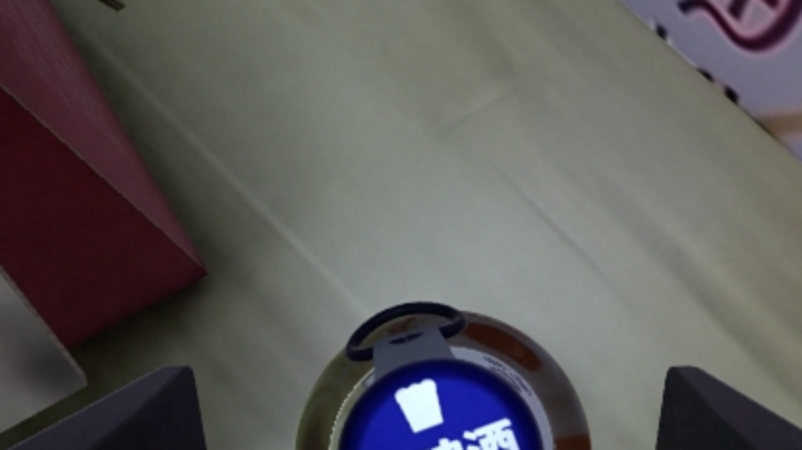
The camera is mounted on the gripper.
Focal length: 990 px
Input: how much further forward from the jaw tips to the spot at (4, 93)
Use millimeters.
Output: Approximately 102 millimeters.
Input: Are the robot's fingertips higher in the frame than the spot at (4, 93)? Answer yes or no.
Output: No.
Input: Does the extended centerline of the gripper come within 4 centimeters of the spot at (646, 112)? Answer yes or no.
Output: No.
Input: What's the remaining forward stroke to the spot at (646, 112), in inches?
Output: Approximately 10.7 inches.
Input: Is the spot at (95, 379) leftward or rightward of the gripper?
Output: Left.
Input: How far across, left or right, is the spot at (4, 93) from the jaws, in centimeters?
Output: 8.2 centimeters left.
